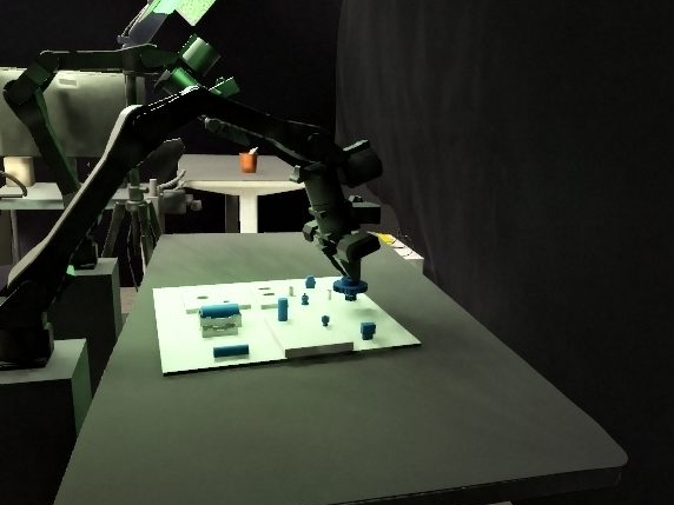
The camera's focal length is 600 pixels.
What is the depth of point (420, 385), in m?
0.813
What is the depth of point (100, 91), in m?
2.268
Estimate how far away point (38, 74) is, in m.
1.146
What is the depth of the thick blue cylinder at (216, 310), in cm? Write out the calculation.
True span ≈ 6.0 cm
Edge pixels: (200, 312), (239, 309)
Apparent span = √((239 − 200)² + (312 − 309)²) = 39 px
Distance = focal length × true span / apparent span = 600 × 6.0 / 39 = 92.3 cm
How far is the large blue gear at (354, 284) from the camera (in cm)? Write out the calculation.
True span ≈ 6.2 cm
Edge pixels: (332, 284), (367, 284)
Apparent span = 367 − 332 = 35 px
Distance = focal length × true span / apparent span = 600 × 6.2 / 35 = 106.3 cm
